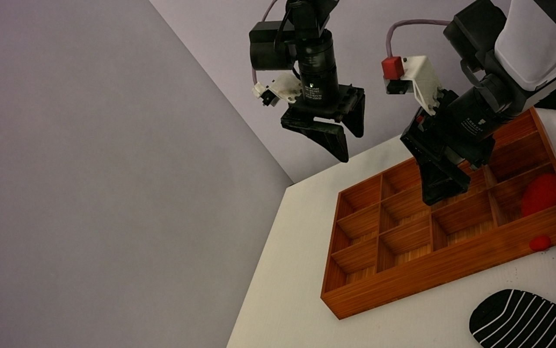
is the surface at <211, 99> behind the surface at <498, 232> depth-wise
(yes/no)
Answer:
yes
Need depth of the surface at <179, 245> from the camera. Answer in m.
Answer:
0.936 metres
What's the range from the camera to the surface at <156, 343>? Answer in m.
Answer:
0.817 metres
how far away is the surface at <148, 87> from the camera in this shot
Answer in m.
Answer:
1.033 metres
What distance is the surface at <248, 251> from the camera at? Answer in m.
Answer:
1.083 metres
